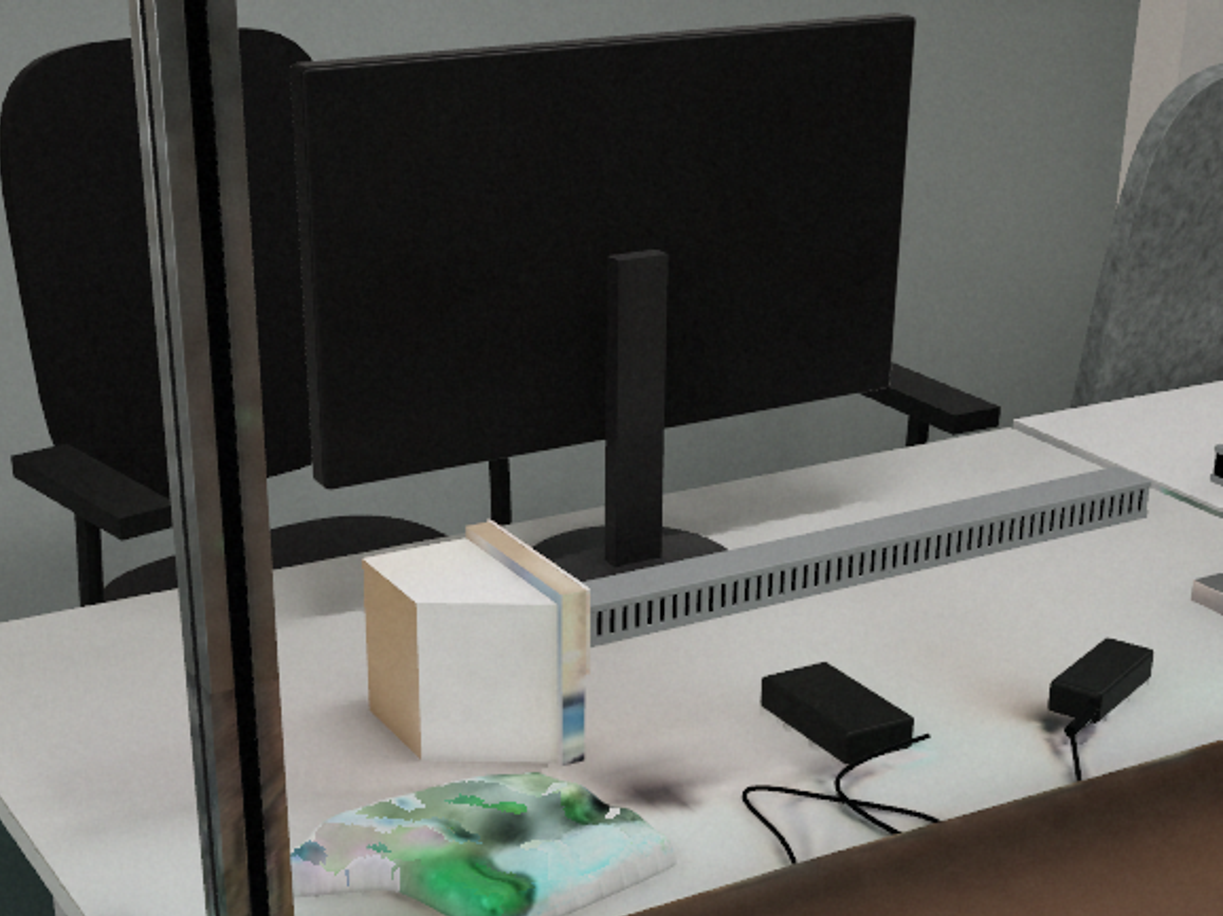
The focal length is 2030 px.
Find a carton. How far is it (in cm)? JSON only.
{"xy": [502, 646], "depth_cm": 151.5}
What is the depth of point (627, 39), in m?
1.709
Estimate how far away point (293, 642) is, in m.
1.762
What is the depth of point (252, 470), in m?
1.028
